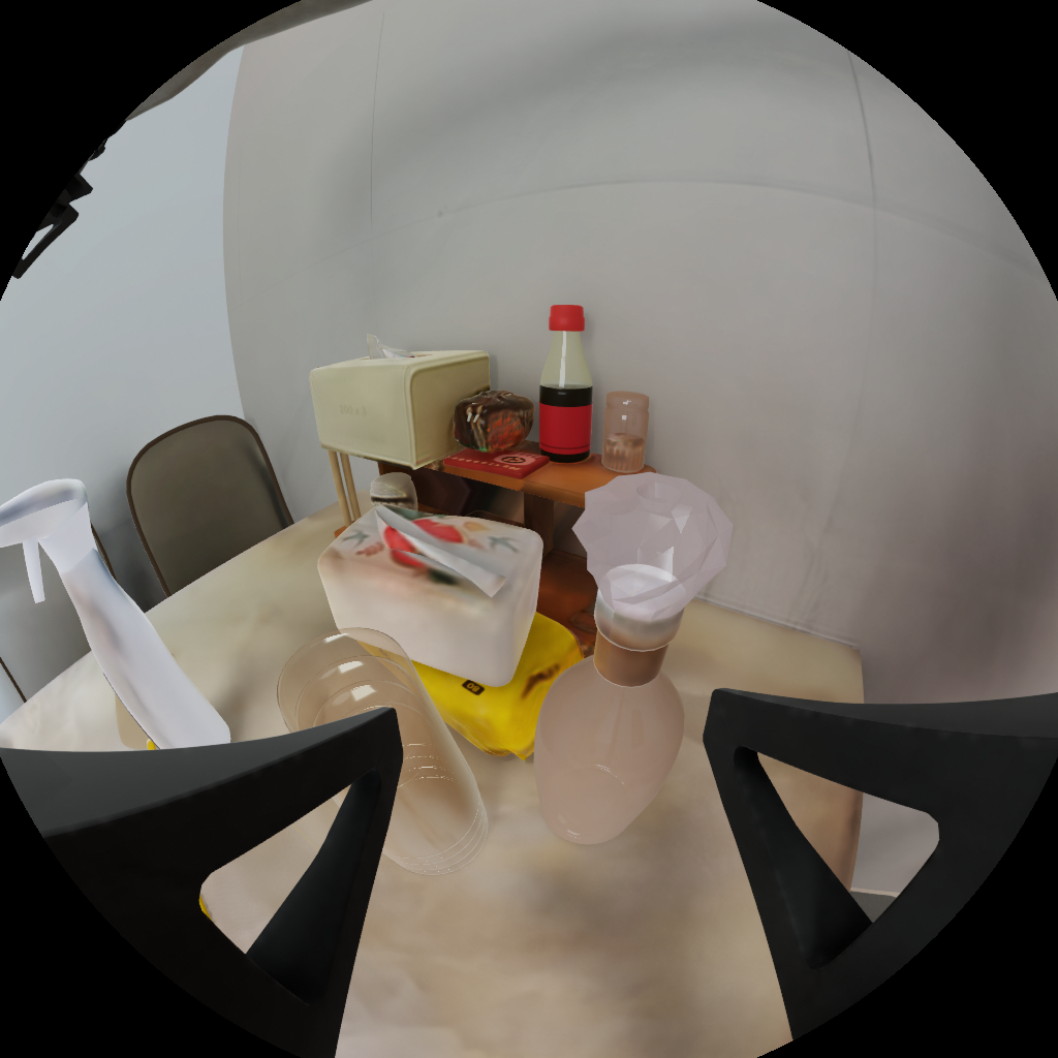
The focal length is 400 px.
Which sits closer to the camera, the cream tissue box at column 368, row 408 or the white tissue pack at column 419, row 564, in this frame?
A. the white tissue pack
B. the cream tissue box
A
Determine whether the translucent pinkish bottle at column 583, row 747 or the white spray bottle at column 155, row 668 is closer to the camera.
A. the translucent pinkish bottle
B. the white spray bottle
A
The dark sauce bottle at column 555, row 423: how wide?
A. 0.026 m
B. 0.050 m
B
